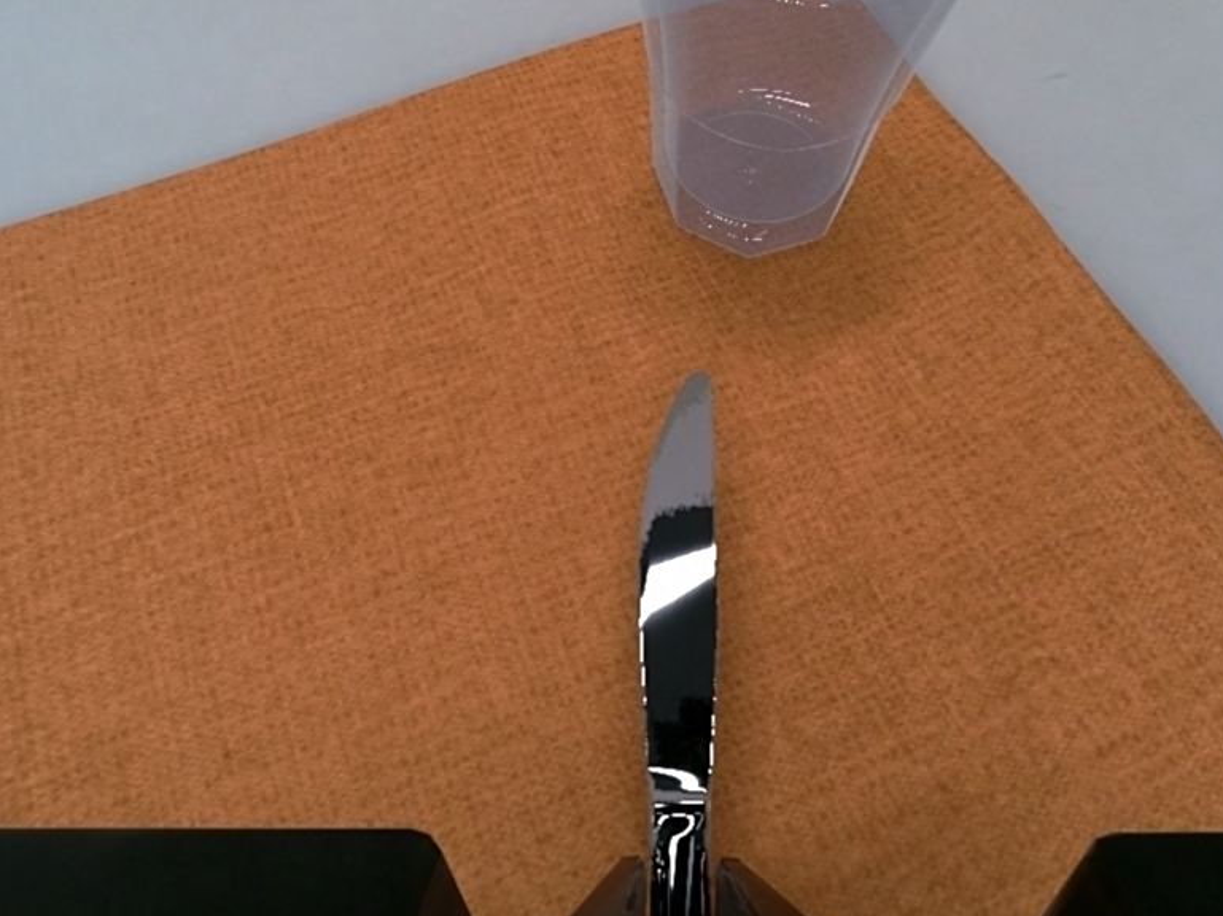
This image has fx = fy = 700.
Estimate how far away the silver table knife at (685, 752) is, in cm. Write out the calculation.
Actual size ≈ 1.3 cm
Endpoints: (646, 752), (714, 752)
Size in the image = 714 - 646 = 68 px
Distance = focal length · actual size / size in the image = 700 · 1.3 / 68 = 13.4 cm
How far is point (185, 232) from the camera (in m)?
0.226
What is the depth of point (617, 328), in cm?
21.5
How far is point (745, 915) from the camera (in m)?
0.091
